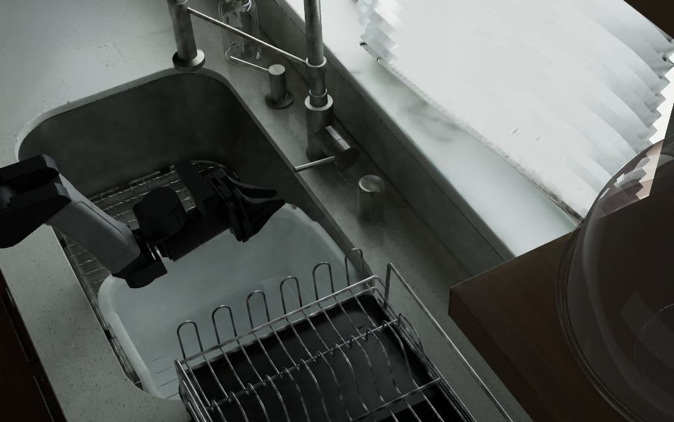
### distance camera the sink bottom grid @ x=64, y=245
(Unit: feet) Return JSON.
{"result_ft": 6.5}

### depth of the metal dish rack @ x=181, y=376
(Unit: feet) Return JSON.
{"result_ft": 4.4}

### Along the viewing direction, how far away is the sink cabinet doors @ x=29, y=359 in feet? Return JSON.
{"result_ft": 5.9}

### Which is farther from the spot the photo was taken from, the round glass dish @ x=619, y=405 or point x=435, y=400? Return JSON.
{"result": "point x=435, y=400"}

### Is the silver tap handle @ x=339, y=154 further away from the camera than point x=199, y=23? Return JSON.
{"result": false}

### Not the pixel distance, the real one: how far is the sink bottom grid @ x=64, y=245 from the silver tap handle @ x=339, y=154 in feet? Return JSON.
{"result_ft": 2.0}

